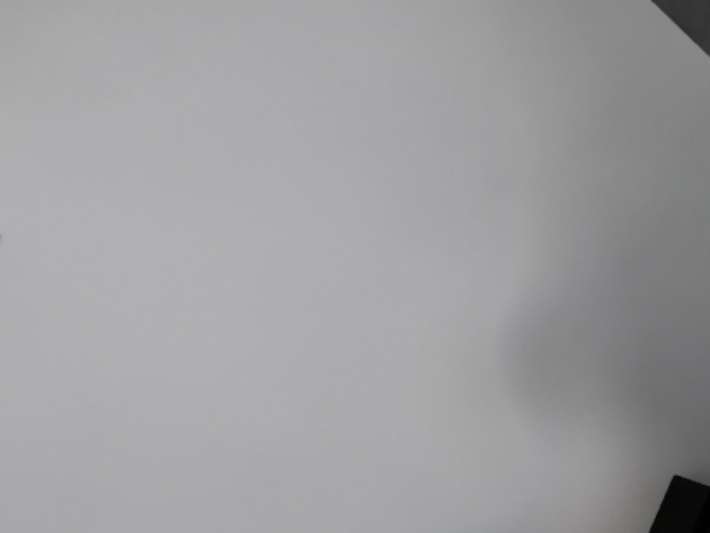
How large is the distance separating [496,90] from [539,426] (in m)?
0.28

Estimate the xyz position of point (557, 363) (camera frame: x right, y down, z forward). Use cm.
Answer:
(17.3, 8.6, 65.8)

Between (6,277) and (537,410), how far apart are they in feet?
1.45

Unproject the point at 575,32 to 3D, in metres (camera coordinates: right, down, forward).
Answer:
(0.181, -0.195, 0.659)

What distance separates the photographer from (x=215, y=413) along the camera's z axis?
21.23 inches

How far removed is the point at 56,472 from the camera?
1.624 ft

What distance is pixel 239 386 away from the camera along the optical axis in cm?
54.6

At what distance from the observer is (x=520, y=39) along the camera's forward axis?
2.093ft

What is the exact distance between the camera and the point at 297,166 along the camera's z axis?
56.3 cm

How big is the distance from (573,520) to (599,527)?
0.03 metres

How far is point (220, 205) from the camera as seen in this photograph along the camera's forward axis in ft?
1.77

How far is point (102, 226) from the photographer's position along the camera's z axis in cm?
50.7

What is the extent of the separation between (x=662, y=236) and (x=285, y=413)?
0.38 m

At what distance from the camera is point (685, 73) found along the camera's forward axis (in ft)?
2.31

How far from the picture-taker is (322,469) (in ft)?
1.88

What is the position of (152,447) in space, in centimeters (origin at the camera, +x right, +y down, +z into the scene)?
(-14.8, 13.2, 52.1)
